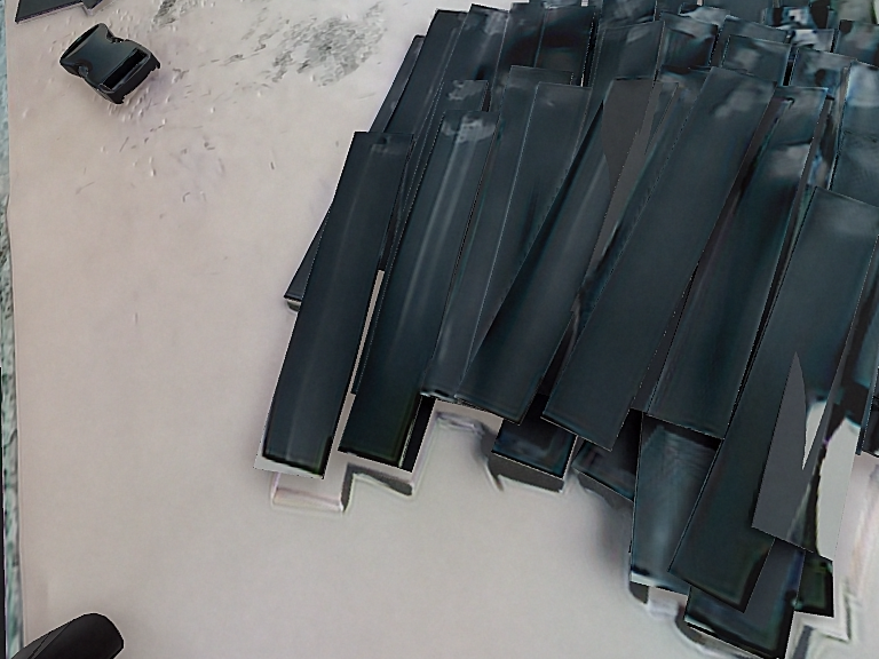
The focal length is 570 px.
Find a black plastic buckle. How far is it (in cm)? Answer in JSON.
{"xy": [125, 61], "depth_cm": 25.0}
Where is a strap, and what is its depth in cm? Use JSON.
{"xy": [806, 298], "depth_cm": 14.6}
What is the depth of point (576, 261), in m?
0.166
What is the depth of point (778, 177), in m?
0.160
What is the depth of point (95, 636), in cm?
15.8
